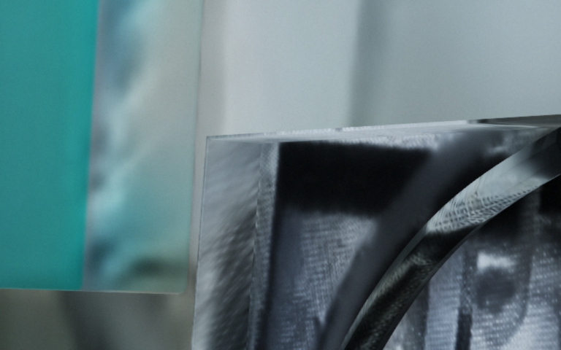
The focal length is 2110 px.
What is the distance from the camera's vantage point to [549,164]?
105.0 cm

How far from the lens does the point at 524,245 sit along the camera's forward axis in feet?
3.61

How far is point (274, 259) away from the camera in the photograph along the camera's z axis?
1295 mm

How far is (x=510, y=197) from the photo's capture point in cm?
108.5

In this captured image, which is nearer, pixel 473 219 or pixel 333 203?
pixel 473 219

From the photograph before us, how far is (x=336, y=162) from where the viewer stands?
124.6 cm

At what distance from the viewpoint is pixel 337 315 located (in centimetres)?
123.7

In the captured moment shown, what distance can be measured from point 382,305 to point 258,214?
17.1cm

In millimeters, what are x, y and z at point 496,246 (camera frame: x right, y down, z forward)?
(115, 38, 1119)

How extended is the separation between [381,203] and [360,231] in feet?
0.08

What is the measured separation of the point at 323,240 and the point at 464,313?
14.2cm

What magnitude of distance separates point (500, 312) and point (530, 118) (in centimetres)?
12.4

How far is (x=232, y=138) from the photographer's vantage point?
1281 millimetres

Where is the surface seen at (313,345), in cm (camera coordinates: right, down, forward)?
(1.9, 10.2, 125.5)

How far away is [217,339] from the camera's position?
1.30 meters

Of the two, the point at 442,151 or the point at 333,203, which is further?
the point at 333,203

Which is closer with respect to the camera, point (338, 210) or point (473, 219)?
point (473, 219)
